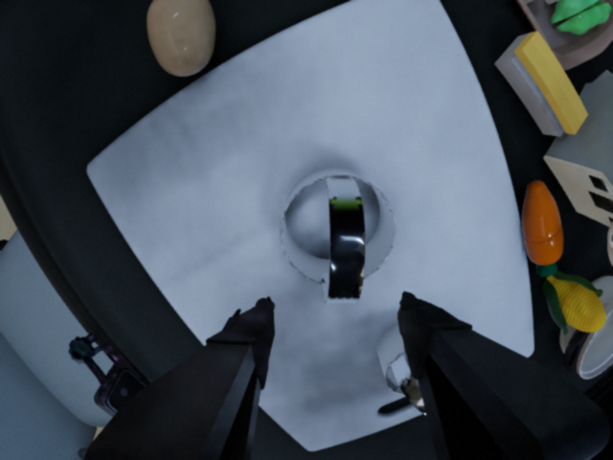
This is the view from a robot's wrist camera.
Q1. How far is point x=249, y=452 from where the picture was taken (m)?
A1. roughly 0.071 m

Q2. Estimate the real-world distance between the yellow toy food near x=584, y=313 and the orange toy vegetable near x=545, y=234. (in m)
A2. roughly 0.081 m

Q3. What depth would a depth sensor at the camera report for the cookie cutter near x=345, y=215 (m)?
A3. roughly 0.128 m

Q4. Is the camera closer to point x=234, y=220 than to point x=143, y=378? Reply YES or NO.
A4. YES

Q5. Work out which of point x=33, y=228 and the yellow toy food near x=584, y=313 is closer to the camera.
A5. the yellow toy food near x=584, y=313

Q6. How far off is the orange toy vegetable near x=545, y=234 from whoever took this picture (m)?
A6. roughly 0.182 m

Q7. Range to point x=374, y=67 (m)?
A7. roughly 0.170 m

